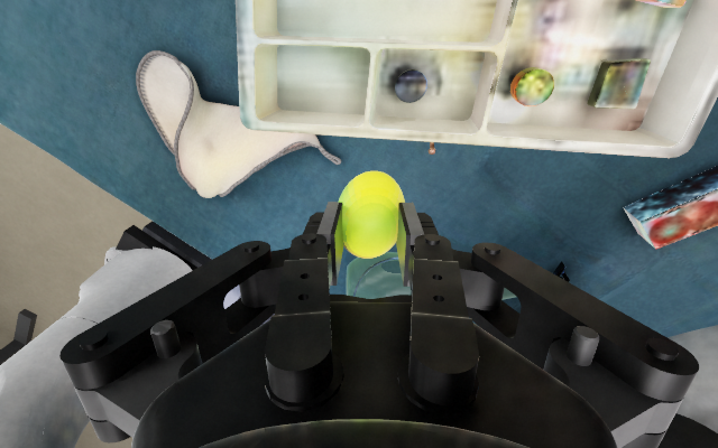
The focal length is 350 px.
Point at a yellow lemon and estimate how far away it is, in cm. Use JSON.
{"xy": [365, 225], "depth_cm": 15.0}
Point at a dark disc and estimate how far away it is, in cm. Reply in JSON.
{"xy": [407, 92], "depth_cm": 18.7}
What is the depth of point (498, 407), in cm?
6.1
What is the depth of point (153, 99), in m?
0.437
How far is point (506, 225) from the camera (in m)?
0.450
